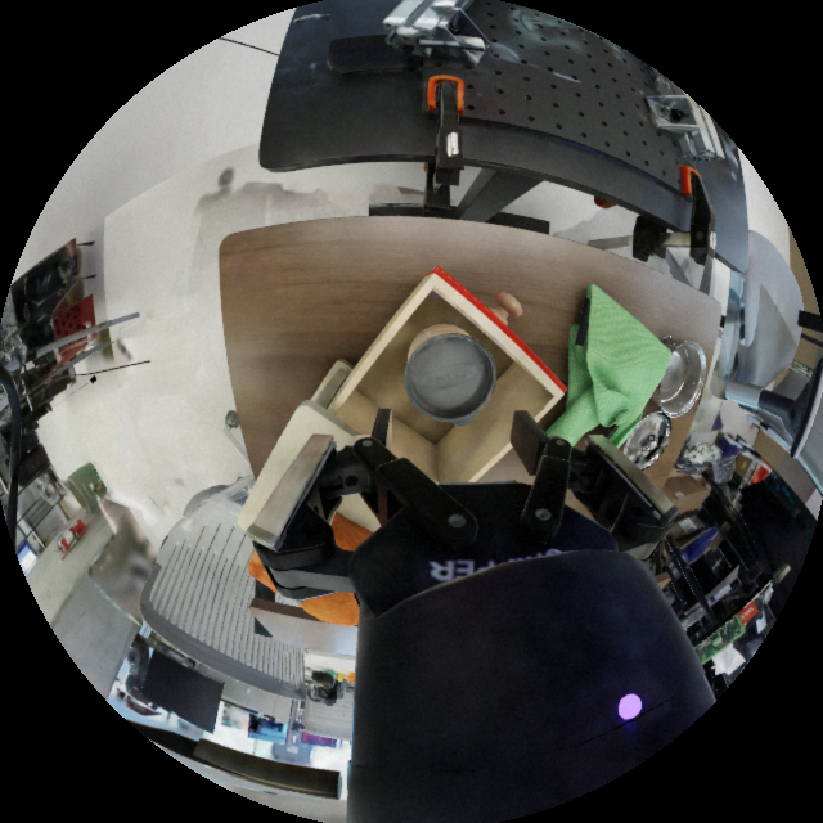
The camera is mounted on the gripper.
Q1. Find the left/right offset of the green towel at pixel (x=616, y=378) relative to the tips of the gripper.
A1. Right 0.172m

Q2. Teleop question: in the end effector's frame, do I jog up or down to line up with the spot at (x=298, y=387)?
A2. Down

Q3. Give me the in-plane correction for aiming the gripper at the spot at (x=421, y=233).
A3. Left 0.015m, then up 0.125m

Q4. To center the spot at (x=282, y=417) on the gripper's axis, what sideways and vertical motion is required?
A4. Left 0.163m, then down 0.050m

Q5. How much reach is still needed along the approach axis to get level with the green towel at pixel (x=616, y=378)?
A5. 0.064m

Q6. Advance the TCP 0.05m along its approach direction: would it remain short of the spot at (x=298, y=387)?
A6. Yep

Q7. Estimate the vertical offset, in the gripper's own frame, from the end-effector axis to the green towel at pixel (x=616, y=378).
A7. Up 0.010m

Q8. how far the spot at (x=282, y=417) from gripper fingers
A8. 0.202m

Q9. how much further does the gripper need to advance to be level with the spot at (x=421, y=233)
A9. 0.103m

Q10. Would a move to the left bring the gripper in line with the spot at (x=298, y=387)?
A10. Yep

